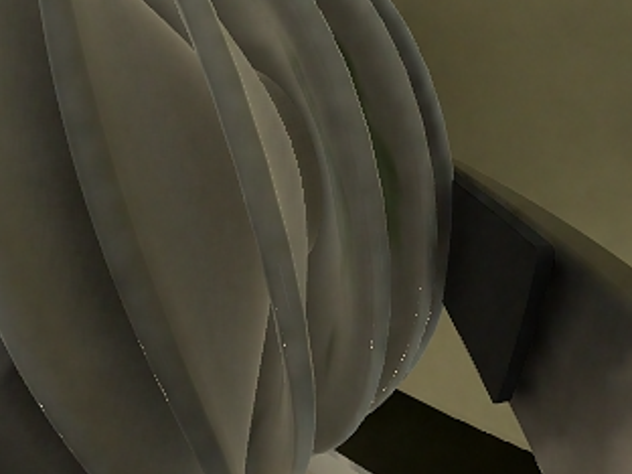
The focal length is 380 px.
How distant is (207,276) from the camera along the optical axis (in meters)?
0.047

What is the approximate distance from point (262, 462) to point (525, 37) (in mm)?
159

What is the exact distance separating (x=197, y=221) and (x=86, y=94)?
24mm

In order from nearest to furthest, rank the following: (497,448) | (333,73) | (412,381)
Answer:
(333,73) < (412,381) < (497,448)

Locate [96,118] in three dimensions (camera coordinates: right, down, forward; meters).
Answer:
(-0.018, -0.010, 0.026)

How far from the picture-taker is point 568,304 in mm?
38

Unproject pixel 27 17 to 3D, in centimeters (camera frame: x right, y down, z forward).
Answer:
(-3.3, -2.6, 2.9)

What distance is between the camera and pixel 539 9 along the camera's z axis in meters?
0.097

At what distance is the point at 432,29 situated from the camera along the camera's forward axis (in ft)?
0.421

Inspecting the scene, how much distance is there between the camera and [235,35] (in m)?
0.109

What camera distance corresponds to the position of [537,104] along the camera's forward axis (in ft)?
0.367

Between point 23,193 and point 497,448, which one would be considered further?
point 497,448

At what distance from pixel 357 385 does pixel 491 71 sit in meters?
0.118

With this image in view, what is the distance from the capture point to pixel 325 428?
0.088 metres

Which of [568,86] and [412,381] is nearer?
[568,86]

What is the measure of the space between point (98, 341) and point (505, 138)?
0.460 feet

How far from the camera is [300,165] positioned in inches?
4.49

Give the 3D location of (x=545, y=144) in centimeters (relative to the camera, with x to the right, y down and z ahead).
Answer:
(8.2, -3.4, 11.5)

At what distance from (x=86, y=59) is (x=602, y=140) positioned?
0.140 meters

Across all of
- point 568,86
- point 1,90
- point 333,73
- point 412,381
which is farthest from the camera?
point 412,381

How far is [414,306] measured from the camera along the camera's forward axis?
74 millimetres

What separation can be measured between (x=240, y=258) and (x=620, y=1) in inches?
5.45

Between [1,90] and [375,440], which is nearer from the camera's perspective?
[1,90]
